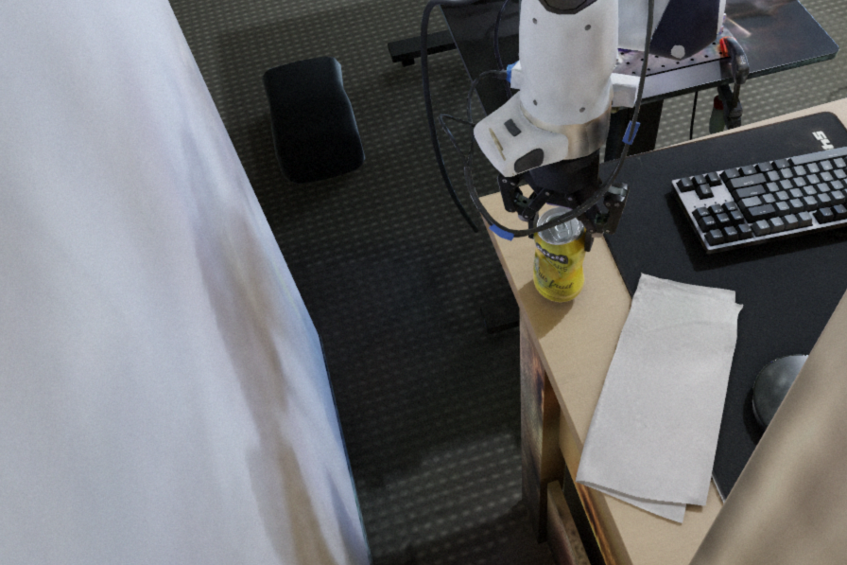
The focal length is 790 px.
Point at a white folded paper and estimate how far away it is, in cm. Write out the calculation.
Pixel: (647, 375)
Edges: (604, 383), (723, 410)
Span in the image = sqrt((723 - 604)**2 + (410 - 383)**2) = 122 px
Actual span ~ 13.5 cm
Distance from the camera = focal length * actual span / span in the image = 790 * 13.5 / 122 = 87.4 cm
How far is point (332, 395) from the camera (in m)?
1.786
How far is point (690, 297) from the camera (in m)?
0.982
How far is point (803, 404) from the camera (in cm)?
39.5
